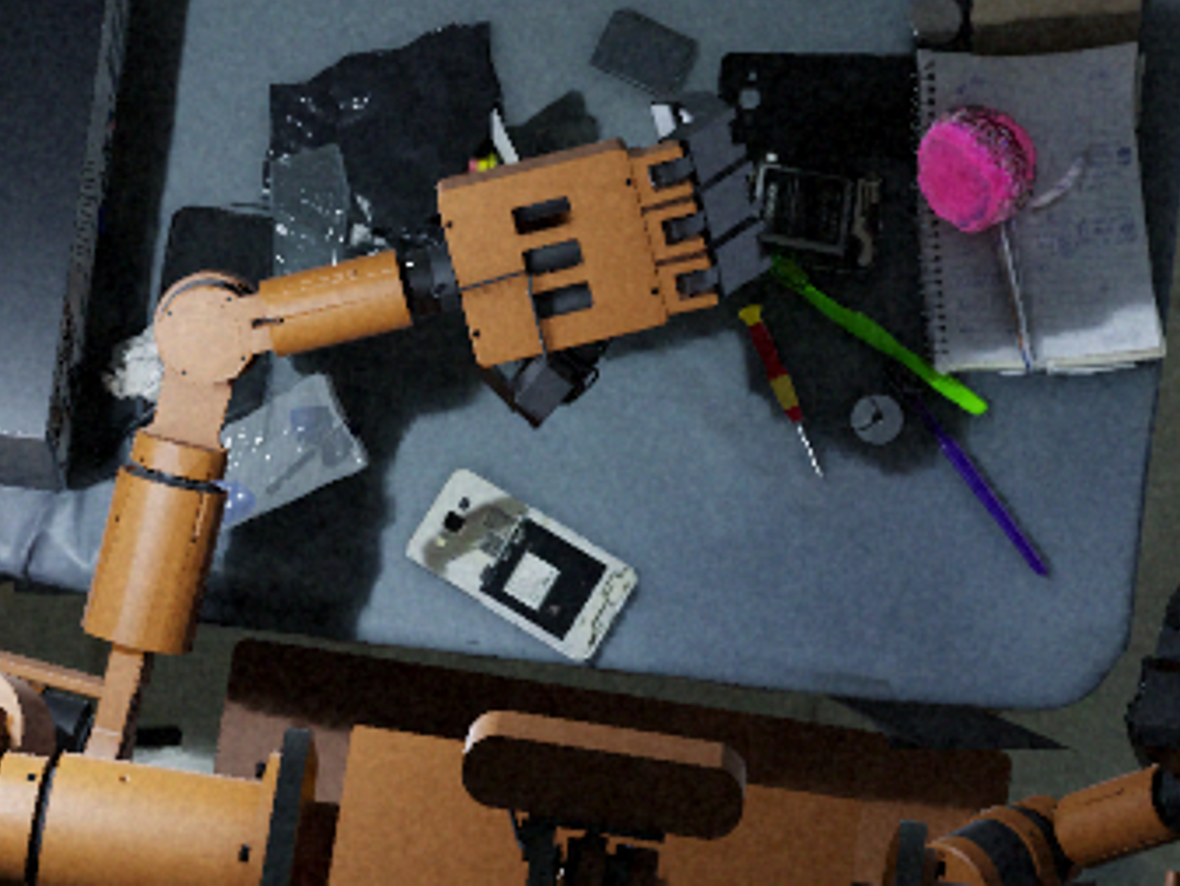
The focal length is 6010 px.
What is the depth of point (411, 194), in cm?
404.5
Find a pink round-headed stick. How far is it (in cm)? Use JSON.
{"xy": [992, 152], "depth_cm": 402.0}
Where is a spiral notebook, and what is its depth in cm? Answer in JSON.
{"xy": [1080, 330], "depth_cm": 405.2}
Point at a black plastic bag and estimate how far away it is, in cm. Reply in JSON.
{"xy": [414, 138], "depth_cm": 407.2}
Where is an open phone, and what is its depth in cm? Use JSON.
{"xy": [554, 565], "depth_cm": 402.7}
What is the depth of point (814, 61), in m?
4.123
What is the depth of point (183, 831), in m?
3.476
